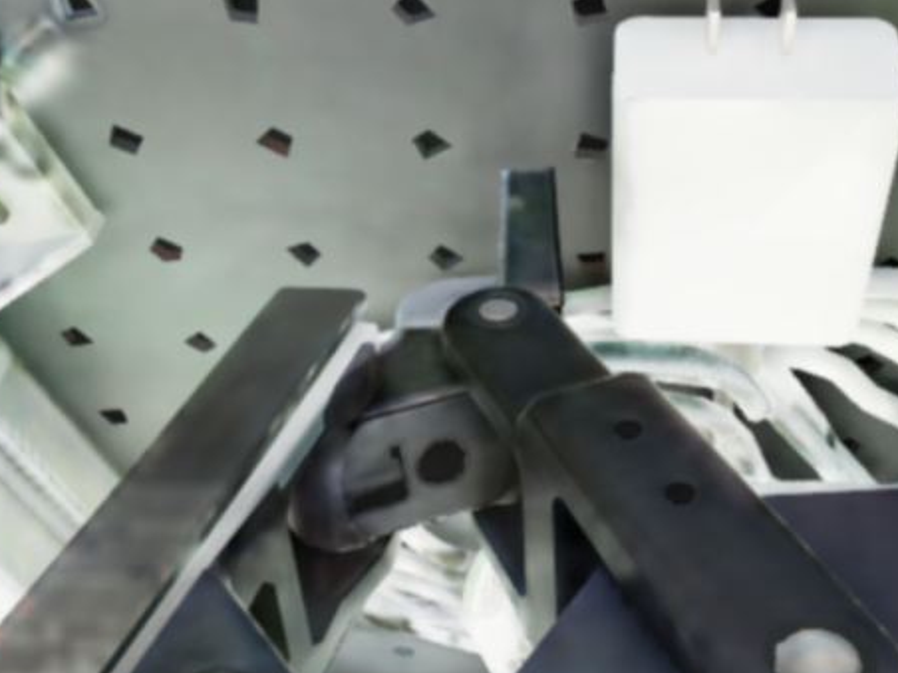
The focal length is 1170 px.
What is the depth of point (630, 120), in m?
0.153
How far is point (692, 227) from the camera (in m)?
0.166
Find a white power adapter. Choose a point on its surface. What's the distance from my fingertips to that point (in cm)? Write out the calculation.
Where the fingertips would meet: pixel (730, 204), depth ≈ 16.9 cm
White power adapter: pixel (710, 257), depth ≈ 17.0 cm
Ahead = object depth - fingertip depth = 17.0 - 16.9 = 0.1 cm
Right of the fingertips ≈ -0.3 cm
Down from the fingertips ≈ 0.8 cm
Straight-line distance = √(ahead² + right² + down²) = √(0.1² + (-0.3)² + 0.8²) = 0.9 cm
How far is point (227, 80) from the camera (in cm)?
18.0
